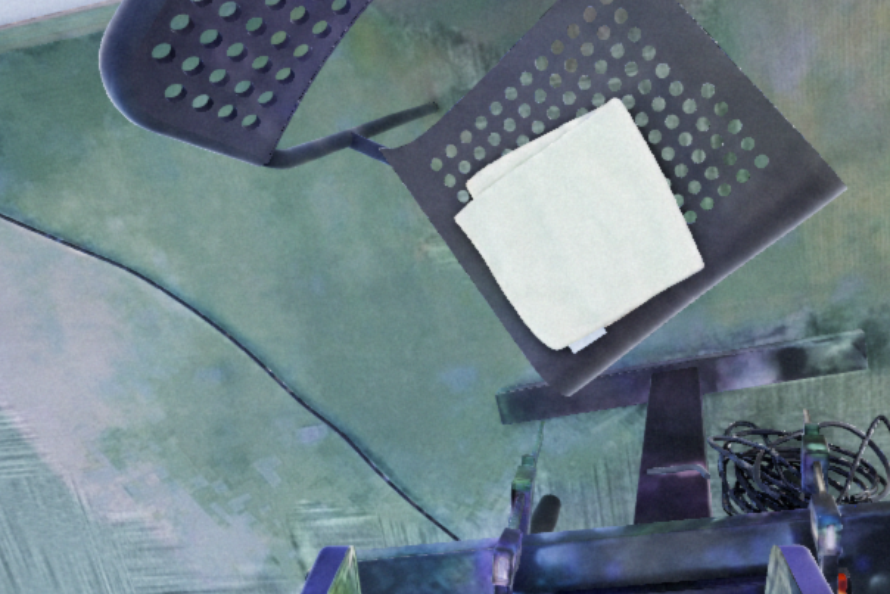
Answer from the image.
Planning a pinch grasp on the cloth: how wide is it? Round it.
21 centimetres.
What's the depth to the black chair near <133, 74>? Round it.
48 centimetres.
